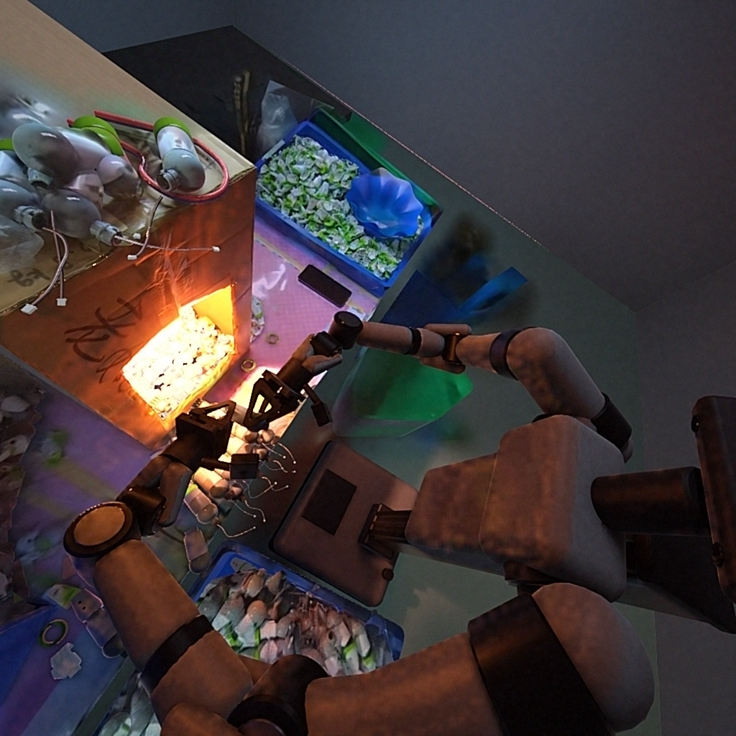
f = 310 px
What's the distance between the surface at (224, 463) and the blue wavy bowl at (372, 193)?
91.5 cm.
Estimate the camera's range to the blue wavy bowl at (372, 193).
99.3 cm.
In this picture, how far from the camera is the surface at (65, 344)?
29.5 cm.
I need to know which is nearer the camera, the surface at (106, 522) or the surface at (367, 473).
The surface at (106, 522).
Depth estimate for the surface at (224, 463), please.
47.4 cm.
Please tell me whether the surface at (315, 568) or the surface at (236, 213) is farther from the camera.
The surface at (315, 568).
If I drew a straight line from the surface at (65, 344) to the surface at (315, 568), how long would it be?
111.5 cm.
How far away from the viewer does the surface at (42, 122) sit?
31.3 cm.
